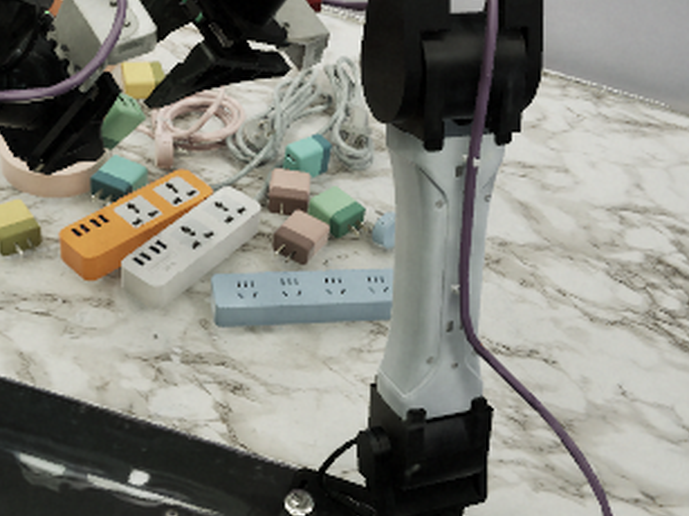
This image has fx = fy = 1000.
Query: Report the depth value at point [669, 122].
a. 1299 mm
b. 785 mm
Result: a. 1299 mm
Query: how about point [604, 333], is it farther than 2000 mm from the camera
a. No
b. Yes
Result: a. No
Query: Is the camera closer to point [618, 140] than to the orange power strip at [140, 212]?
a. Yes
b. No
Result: b. No
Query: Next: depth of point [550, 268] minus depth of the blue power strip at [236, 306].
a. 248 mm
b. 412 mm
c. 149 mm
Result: c. 149 mm
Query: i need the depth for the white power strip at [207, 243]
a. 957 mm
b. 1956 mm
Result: a. 957 mm
